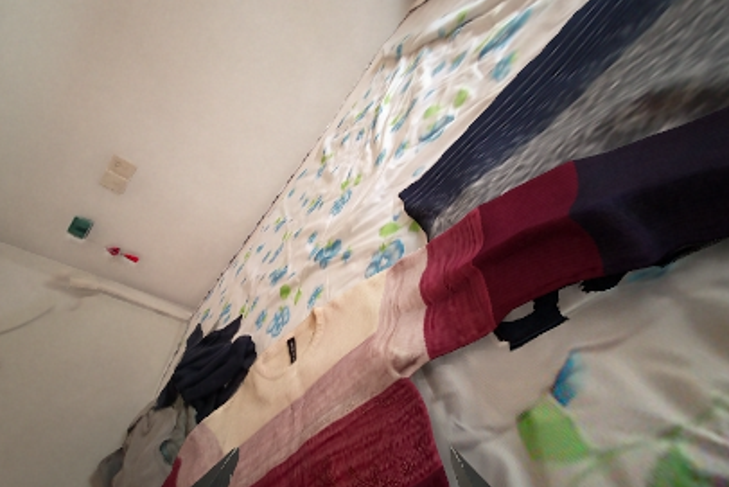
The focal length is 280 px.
> State the lateral offset of the spot at [318, 468] with respect to the gripper tips. Give it in inches. Return JSON. Positive means right.
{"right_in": -1.5}
> State the lateral offset of the spot at [692, 97] with respect to the gripper tips. Give it in inches. Return JSON. Use signs: + is right.
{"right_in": 11.7}
> Please estimate how far the spot at [692, 97] lies ahead of the gripper tips along its pointing axis. Give it in inches. Return JSON.
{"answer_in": 3.9}
> Project the fingertip-to-spot at [318, 468] vector onto the approach axis: how long is it? Give it in inches. Return JSON.
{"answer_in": 7.3}
> Which vertical way does the arm shift, in its camera's picture, to aim straight at the spot at [318, 468]? Return JSON.
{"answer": "down"}
